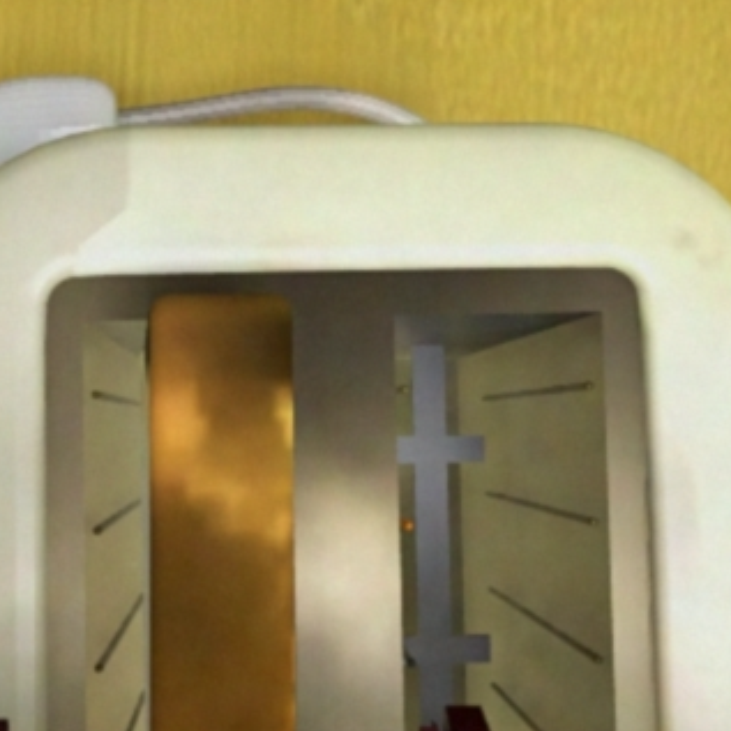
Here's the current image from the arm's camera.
1. Can you tell if the point at (545,471) is closer to the camera than the point at (554,153)? Yes or no?
no
2. Does the point at (538,515) sit beyond the 30 cm mark from the camera? Yes or no?
no
3. Quick check: how far is the point at (496,683) from the point at (554,153), in centimeters? Round it. Number only.
12
